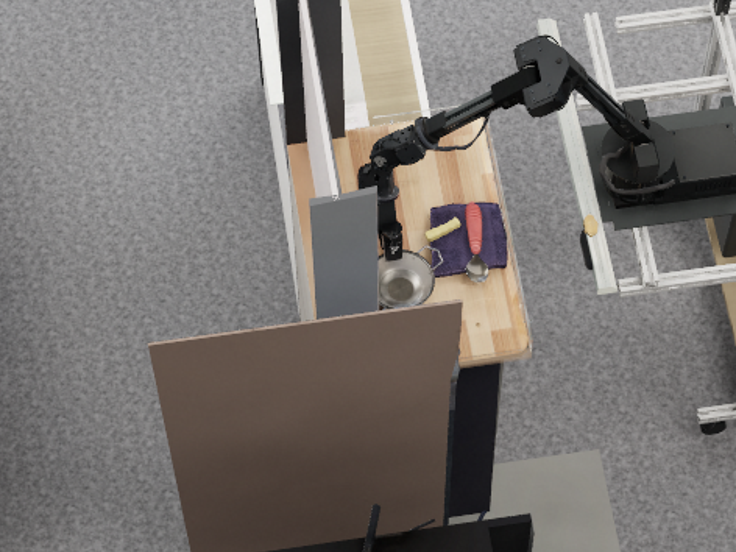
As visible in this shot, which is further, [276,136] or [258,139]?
[258,139]

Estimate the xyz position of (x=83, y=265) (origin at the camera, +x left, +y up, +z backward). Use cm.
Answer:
(48.5, 1.7, -413.5)

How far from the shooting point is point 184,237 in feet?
13.643

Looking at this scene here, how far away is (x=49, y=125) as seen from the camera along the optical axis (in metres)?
4.264

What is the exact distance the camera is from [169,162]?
4.227m

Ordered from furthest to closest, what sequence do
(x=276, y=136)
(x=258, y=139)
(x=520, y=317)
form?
(x=258, y=139) > (x=276, y=136) > (x=520, y=317)

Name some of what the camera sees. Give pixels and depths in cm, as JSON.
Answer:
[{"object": "purple cloth", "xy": [457, 254], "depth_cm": 344.7}]

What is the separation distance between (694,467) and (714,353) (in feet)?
0.694

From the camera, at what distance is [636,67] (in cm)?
430.9

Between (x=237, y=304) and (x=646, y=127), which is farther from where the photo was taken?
(x=237, y=304)

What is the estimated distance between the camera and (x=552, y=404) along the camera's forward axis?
4.007 m

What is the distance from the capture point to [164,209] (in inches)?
164.73

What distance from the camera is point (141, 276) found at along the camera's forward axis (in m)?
4.124

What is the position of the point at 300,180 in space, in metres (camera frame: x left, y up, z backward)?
(0.098, 0.139, -3.518)

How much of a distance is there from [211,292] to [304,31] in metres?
1.024

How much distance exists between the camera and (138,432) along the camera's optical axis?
3991 mm

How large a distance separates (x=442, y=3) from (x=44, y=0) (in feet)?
2.358

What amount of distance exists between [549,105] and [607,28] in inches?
47.54
